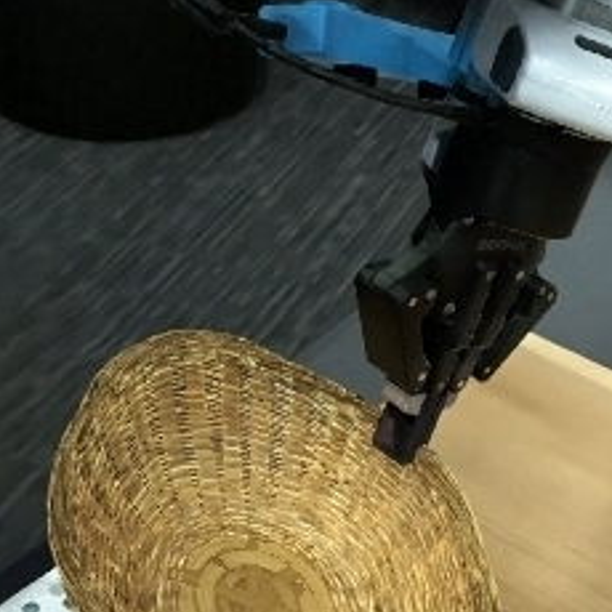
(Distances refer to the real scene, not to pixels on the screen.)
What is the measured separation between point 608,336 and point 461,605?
1.998 meters

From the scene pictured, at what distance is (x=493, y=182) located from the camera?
1.771 feet

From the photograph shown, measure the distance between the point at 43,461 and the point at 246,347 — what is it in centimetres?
163.2

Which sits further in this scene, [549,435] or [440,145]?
[549,435]

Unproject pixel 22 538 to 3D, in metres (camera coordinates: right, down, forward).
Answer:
(-0.431, 0.354, 2.072)

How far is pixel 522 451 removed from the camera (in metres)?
0.818

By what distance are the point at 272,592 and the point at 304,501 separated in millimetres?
53

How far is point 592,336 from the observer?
249.8 centimetres

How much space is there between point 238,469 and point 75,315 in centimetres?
189.6

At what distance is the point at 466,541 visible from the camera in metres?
0.574

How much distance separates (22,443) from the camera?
2234mm

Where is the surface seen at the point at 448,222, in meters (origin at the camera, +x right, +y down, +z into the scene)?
(0.060, -0.035, 0.550)

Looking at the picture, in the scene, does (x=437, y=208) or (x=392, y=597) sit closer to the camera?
(x=437, y=208)

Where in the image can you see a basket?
[262,610]

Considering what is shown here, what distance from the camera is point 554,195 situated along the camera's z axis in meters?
0.542

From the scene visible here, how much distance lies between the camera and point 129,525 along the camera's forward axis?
24.05 inches

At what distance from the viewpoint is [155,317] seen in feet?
8.208
